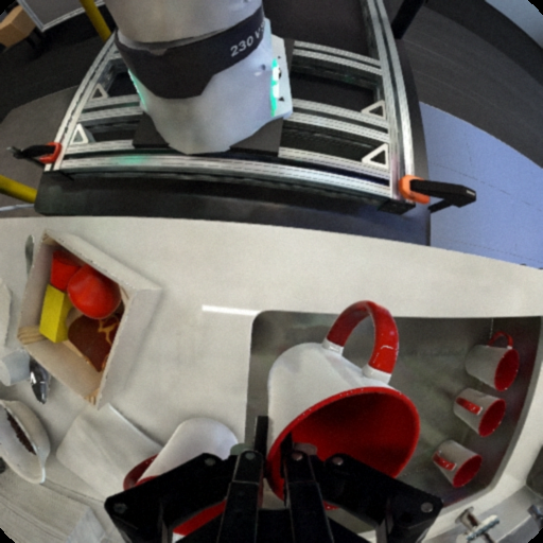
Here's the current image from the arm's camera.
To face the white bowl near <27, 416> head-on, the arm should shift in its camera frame down.
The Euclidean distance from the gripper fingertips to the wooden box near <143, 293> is 0.147 m.
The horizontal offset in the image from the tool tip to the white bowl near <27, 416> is 0.350 m to the left.
